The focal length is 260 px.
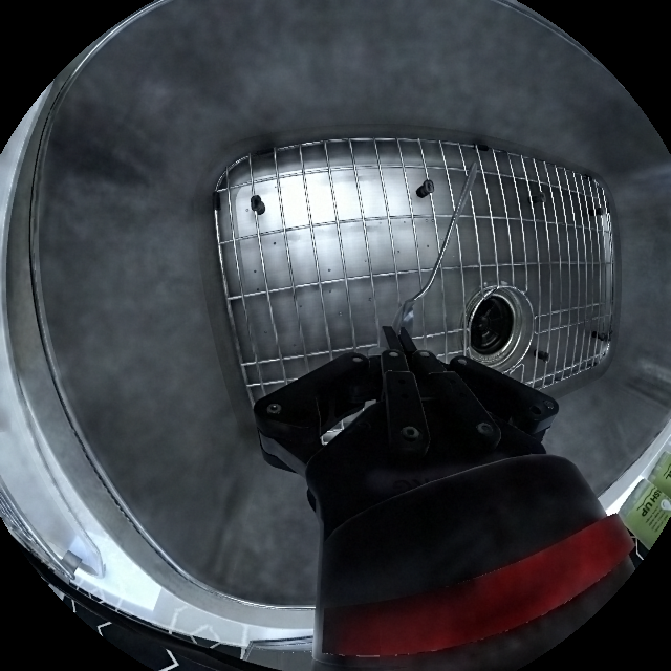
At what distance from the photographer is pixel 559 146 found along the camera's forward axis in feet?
0.652

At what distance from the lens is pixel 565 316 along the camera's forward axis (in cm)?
32.7

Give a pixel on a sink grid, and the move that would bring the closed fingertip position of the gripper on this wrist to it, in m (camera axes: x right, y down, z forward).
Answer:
(258,206), offset (-0.115, -0.134, 0.068)

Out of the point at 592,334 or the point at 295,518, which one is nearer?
the point at 295,518

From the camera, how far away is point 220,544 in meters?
0.160

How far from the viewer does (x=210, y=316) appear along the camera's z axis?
0.255m

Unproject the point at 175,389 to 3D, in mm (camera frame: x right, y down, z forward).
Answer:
(-126, 42, 177)

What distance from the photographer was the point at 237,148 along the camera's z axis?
0.727 ft

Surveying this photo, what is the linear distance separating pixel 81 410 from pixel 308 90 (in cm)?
27.7

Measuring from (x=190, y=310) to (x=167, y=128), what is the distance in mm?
166

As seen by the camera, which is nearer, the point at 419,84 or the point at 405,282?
the point at 419,84

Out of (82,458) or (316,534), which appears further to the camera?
(316,534)

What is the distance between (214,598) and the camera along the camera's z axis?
11.3 centimetres

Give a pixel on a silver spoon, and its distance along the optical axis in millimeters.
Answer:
(399, 319), 154 millimeters

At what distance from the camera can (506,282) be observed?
307mm

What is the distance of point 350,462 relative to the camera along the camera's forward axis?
0.067 meters

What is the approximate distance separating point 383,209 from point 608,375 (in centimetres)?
53.7

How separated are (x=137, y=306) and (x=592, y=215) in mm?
657

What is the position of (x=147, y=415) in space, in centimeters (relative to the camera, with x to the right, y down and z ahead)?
(-12.5, 5.3, 13.7)
